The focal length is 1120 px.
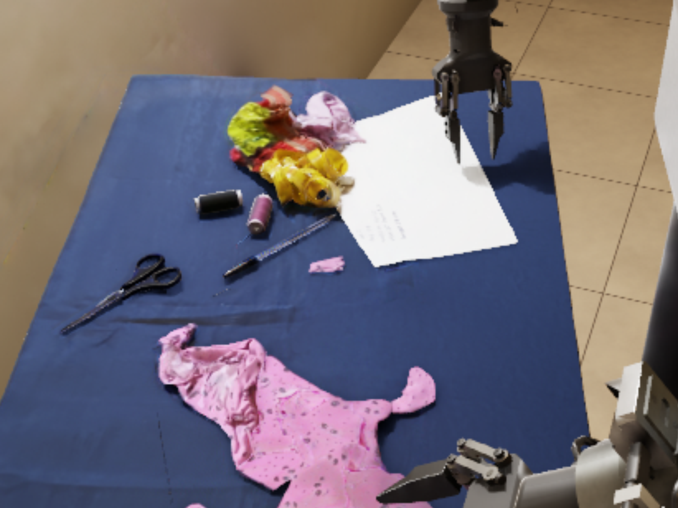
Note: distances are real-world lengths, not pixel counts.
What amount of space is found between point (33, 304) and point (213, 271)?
2.008 ft

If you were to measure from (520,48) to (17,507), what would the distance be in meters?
2.388

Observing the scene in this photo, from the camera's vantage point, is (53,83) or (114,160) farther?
(53,83)

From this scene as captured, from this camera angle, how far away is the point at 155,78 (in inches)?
61.58

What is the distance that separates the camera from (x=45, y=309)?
3.926 ft

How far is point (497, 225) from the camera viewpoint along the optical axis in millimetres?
1287

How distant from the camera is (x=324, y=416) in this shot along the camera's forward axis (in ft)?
3.469

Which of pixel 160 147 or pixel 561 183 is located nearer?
pixel 160 147

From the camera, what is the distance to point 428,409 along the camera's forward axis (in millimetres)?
1074

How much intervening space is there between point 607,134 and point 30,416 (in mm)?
1998

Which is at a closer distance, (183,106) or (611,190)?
(183,106)

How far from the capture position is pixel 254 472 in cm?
101.7

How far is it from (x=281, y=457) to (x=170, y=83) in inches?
27.63

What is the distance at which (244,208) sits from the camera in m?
1.328

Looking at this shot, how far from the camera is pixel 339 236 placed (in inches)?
50.48

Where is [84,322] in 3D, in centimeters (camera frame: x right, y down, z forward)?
(-26.8, 7.2, 117.9)

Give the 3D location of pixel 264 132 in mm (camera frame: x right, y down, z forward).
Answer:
(-93, -152, 1396)

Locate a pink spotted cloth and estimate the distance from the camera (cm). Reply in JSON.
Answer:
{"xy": [329, 457], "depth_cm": 101.9}

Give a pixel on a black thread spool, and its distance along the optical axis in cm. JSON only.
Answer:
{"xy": [210, 202], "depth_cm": 130.7}

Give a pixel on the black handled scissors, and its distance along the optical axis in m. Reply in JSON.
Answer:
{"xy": [150, 271], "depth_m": 1.231}
